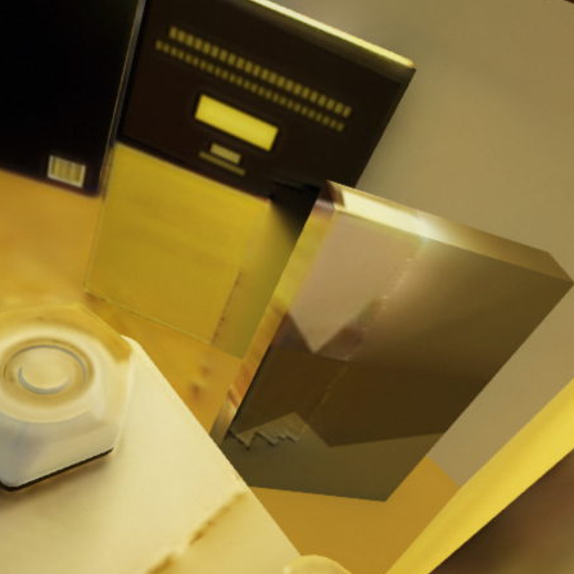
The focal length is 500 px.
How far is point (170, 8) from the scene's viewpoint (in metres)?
0.315

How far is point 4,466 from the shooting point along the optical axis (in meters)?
0.163

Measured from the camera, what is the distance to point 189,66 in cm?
33.1

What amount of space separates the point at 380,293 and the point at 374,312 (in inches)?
0.50

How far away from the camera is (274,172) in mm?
360

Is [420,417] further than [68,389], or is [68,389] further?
[420,417]

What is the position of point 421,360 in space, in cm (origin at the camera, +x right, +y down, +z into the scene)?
(7.8, 4.2, 29.6)

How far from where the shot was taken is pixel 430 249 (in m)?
0.248

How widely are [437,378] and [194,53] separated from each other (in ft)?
0.841

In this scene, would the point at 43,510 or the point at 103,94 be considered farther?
the point at 103,94

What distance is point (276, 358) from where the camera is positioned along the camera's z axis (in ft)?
0.911

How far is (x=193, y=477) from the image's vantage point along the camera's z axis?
203mm

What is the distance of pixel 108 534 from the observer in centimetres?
17.2

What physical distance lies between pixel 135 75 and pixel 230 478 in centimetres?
27.0

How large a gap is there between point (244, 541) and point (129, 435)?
0.062 meters

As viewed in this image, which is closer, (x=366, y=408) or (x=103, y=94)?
(x=366, y=408)

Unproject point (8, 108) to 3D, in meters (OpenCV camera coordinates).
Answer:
(-0.285, -0.183, 0.505)
